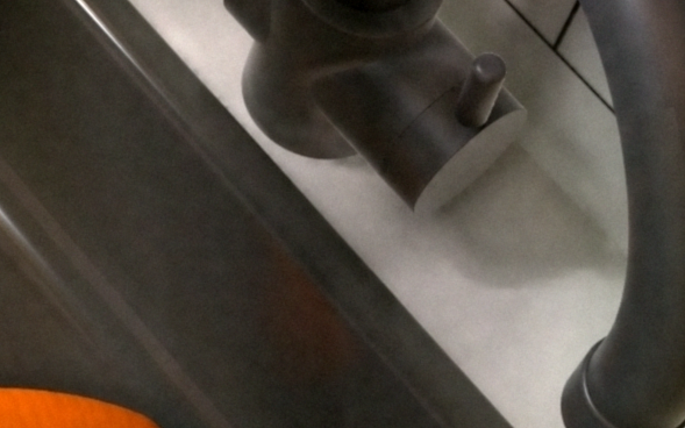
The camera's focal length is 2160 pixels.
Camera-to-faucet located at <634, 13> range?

33.1 centimetres.

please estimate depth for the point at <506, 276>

46.4 centimetres.

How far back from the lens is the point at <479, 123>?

43.1 centimetres.

